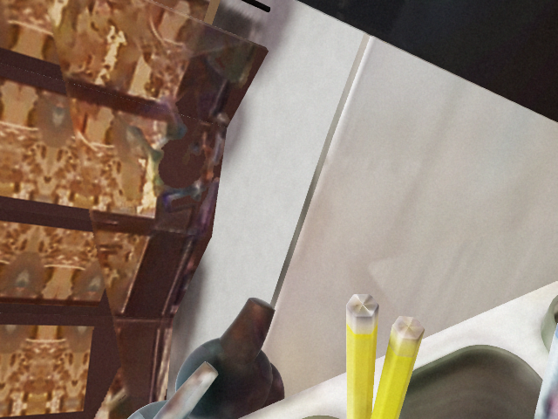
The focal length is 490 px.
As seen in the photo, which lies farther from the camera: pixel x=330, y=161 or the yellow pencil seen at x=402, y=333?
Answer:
I'd go with pixel x=330, y=161.
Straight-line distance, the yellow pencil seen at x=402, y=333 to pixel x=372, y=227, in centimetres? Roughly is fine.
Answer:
roughly 27 cm
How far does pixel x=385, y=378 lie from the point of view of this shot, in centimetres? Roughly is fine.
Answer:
Roughly 12 cm from the viewpoint.
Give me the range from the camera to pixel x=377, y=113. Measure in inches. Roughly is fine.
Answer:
I'd estimate 16 in.
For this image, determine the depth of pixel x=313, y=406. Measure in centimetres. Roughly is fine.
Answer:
I'd estimate 18 cm.
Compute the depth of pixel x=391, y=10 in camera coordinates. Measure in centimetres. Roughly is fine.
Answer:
Roughly 11 cm.
